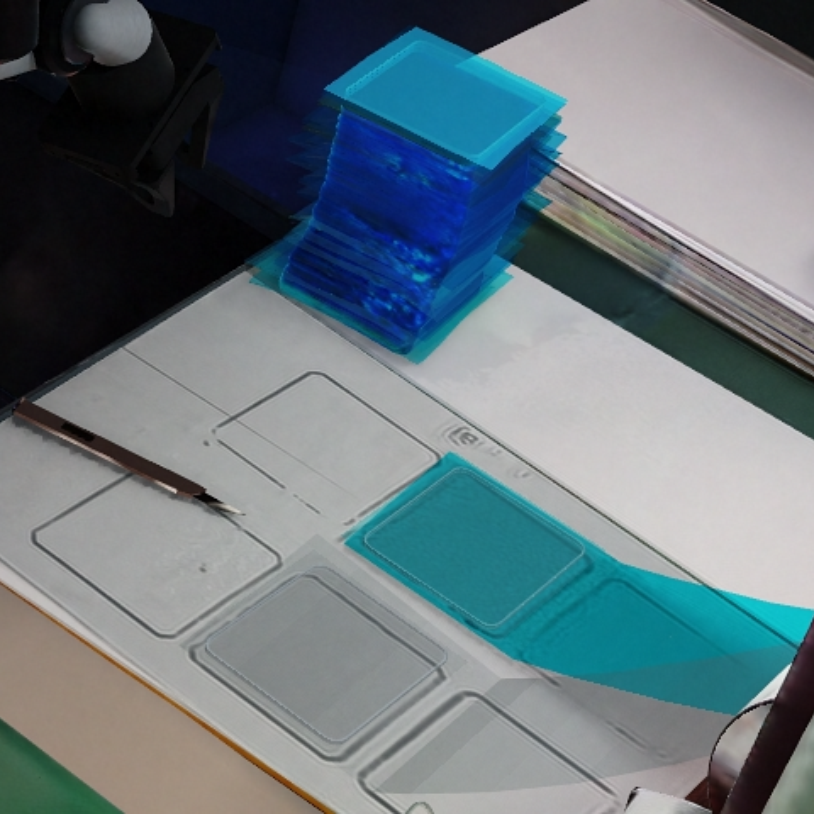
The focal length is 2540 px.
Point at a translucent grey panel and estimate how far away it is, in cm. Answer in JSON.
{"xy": [338, 650], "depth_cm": 150.6}
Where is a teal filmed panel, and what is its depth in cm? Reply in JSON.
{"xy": [455, 550], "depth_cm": 160.0}
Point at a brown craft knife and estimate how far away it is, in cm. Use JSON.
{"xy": [128, 463], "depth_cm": 159.5}
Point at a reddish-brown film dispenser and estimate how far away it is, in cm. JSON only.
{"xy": [752, 672], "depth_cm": 136.5}
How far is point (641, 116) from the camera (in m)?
2.018
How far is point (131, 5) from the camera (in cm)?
135.0
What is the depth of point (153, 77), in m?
1.387
